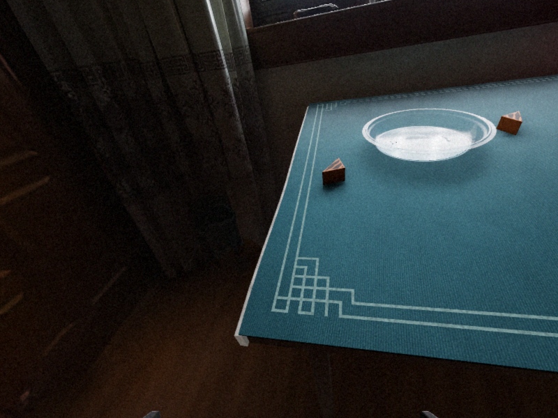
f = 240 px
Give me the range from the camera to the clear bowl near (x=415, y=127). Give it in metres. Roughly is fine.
Approx. 0.55 m
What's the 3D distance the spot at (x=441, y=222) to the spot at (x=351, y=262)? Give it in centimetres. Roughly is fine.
Approx. 14 cm
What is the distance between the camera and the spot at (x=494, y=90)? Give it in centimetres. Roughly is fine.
Approx. 66 cm
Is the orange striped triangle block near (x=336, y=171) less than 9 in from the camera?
No
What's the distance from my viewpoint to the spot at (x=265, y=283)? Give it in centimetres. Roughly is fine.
Approx. 29 cm
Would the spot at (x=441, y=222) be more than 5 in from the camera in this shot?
Yes
